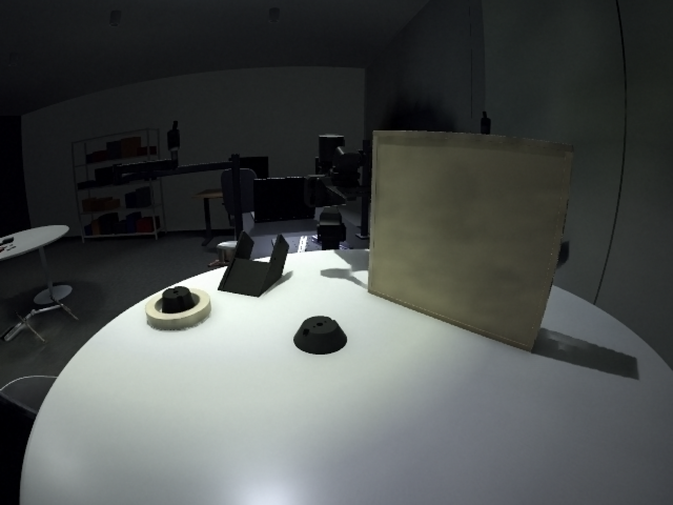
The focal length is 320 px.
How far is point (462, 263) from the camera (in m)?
0.43
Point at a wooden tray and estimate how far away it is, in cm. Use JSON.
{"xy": [493, 267], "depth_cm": 40.1}
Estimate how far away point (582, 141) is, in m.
0.85
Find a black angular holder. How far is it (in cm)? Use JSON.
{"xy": [253, 279], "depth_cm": 57.1}
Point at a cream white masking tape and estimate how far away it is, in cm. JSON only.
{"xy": [203, 297], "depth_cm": 50.2}
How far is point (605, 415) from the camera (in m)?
0.24
